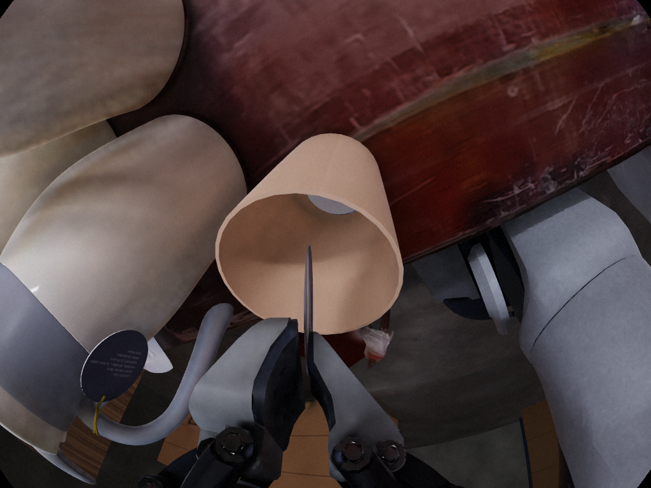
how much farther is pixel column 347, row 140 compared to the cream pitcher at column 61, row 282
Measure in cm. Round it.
10 centimeters
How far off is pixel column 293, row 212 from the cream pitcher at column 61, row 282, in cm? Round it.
18 centimeters
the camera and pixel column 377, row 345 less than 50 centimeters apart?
no
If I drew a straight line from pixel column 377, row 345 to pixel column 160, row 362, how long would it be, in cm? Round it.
60 centimeters
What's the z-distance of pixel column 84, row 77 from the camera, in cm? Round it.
9 centimeters
